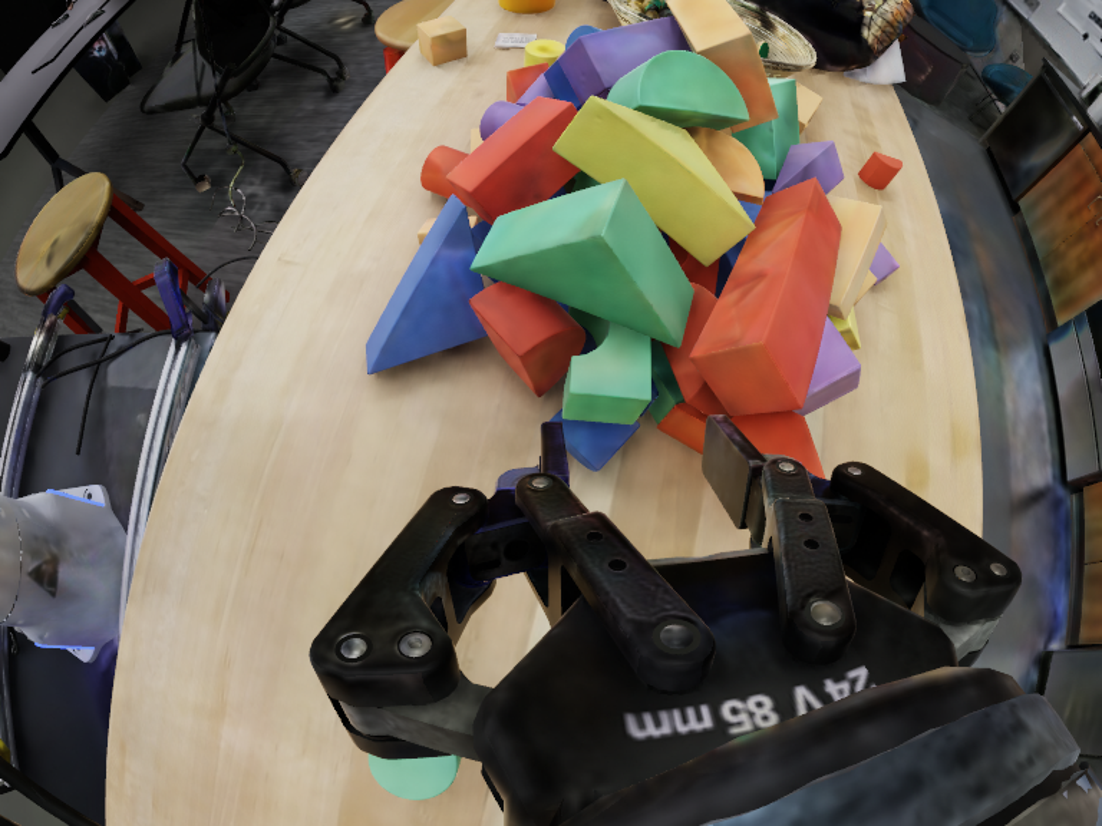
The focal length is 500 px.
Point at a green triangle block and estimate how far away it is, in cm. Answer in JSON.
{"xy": [578, 267], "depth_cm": 19.7}
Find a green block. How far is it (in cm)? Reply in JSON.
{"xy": [617, 379], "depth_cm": 21.9}
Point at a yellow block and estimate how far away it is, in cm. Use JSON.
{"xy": [695, 187], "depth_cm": 22.1}
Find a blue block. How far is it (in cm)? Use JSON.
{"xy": [441, 296], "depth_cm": 25.5}
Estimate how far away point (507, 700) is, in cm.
6.3
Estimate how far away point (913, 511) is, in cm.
9.3
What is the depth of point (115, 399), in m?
0.401
